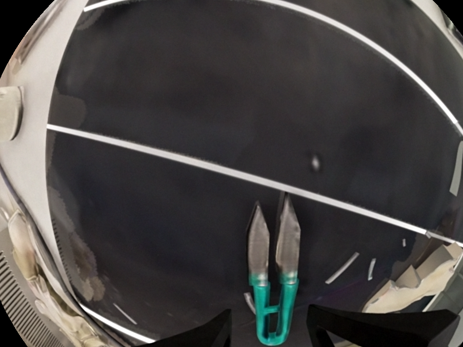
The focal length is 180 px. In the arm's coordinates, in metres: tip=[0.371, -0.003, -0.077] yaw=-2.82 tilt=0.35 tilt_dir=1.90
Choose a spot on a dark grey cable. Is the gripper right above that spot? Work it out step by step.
Dark grey cable: at (64, 286)
Where the gripper would land: (268, 304)
Offset right in the image ≈ -0.185 m
Offset up in the image ≈ -0.024 m (measured parallel to the ground, though from here the point appears above the landing spot)
Image right, in the arm's axes = (cos(yaw), sin(yaw)) = (cos(-2.82), sin(-2.82)) = (-0.949, -0.316)
Image up, in the arm's axes = (-sin(yaw), cos(yaw)) = (0.316, -0.949)
Move = offset right × image right + offset up × image up = -0.185 × (-0.949, -0.316) + (-0.024) × (0.316, -0.949) = (0.168, 0.081) m
New position = tip + move = (0.371, -0.003) + (0.168, 0.081) = (0.539, 0.078) m
Distance to move = √(0.168² + 0.081²) = 0.187 m
Lined up (within 0.02 m)? 0.187 ≥ 0.02, so no
